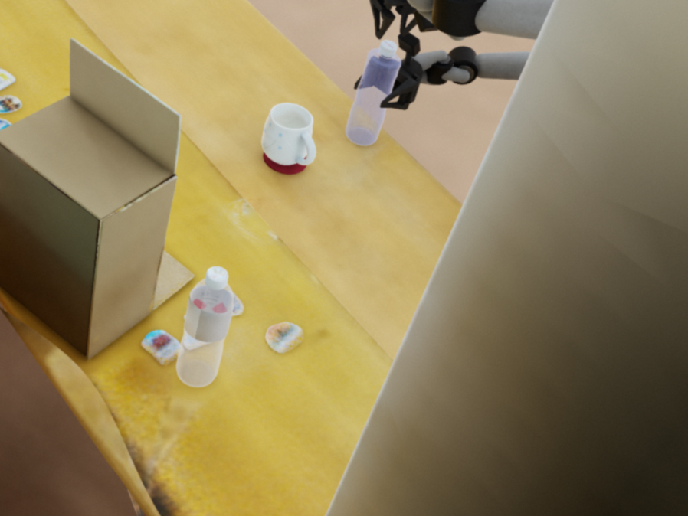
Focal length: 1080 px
Give me the depth of the brown cardboard box at x=61, y=277.
Answer:
about 1.6 m
Find the real distance, not the image one, between the white mug at x=288, y=142 and the brown cardboard box at x=61, y=277.
Answer:
about 0.6 m
Distance, the translucent water bottle at x=366, y=109 to the sticker at x=286, y=335?
Answer:
about 0.6 m
please estimate depth for the translucent water bottle at x=366, y=109
Answer:
about 2.2 m
Compared with the sticker at x=286, y=335, is the white mug at x=288, y=142 closer to the camera? Return a boolean.
Answer:
false
Does point x=244, y=37 appear deeper in the image than point x=24, y=171? Return a boolean.
Answer:
true
Roughly how far is point x=407, y=255 from point x=383, y=24 in the actual scene?
Answer:
about 0.4 m
